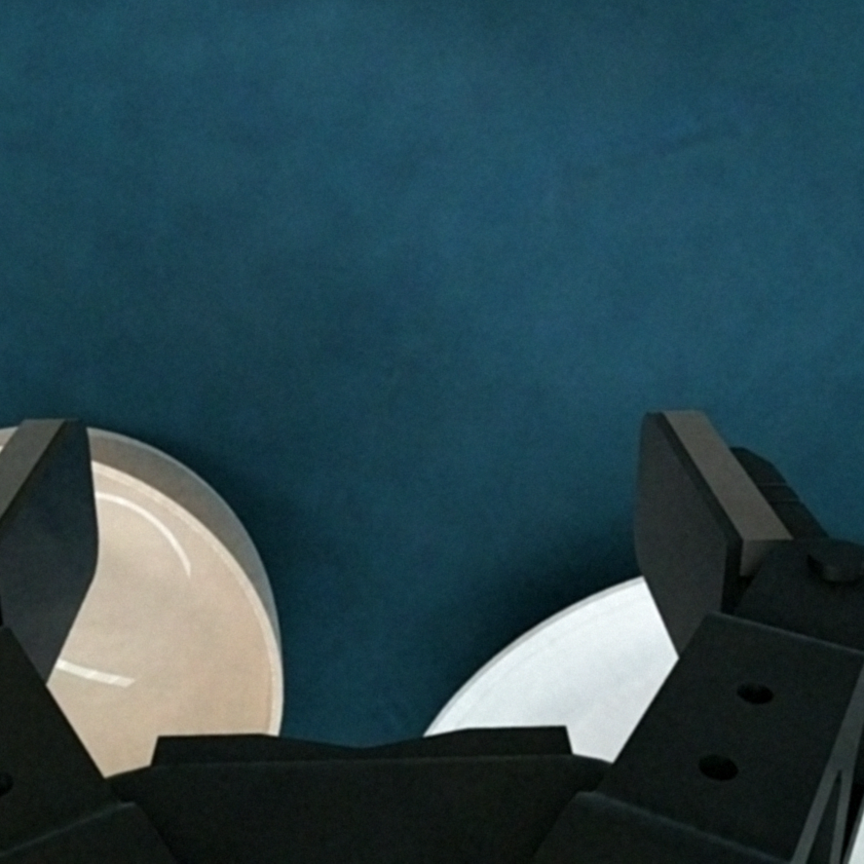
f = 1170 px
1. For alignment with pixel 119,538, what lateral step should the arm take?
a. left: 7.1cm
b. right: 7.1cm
a.
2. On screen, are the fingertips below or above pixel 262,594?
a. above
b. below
a.
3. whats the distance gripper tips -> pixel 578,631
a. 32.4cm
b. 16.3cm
b.
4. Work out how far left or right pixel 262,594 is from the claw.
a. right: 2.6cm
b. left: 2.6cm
b.
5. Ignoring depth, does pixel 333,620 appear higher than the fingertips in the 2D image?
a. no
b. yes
a.
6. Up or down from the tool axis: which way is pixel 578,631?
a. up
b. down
b.
